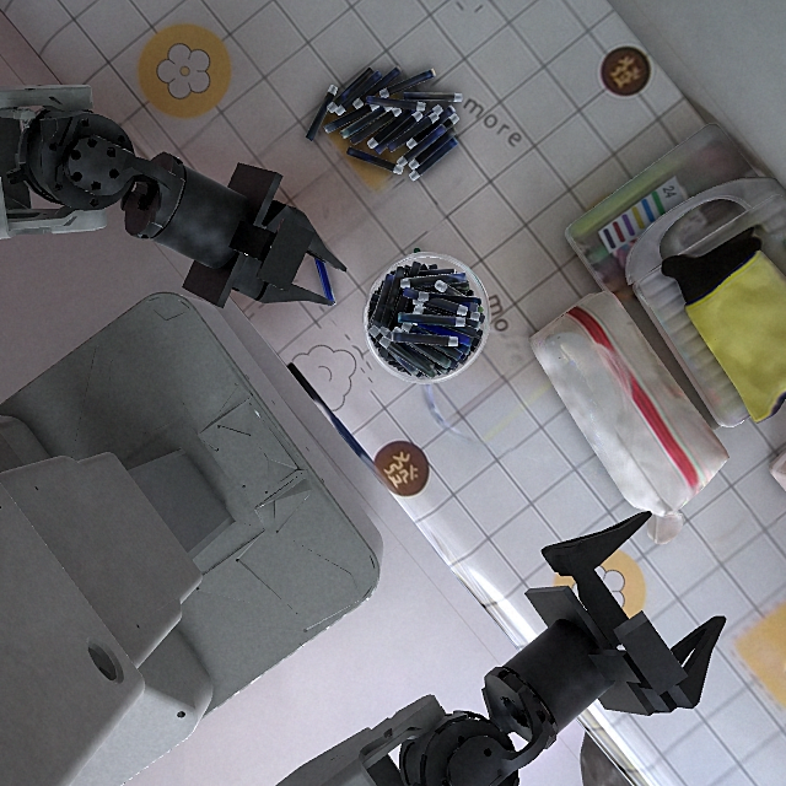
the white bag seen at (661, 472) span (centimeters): 18.1
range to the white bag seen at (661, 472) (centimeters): 89.6
